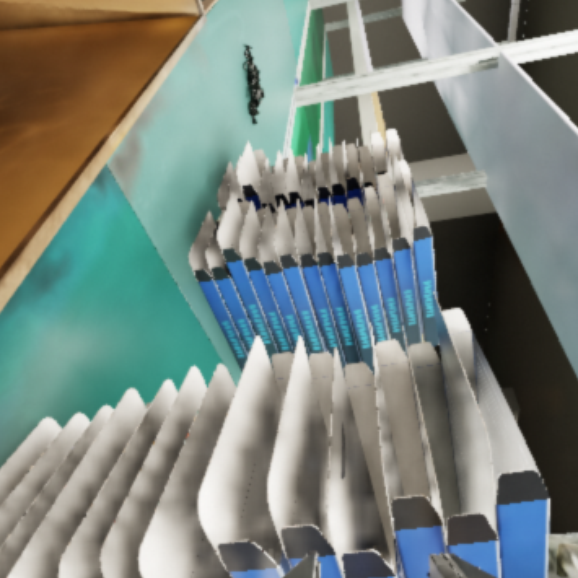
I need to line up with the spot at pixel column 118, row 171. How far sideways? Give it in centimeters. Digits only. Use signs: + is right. -15.7
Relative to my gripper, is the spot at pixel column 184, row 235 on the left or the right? left
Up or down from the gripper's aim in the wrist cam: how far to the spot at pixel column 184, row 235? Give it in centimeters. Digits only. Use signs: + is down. -6.8
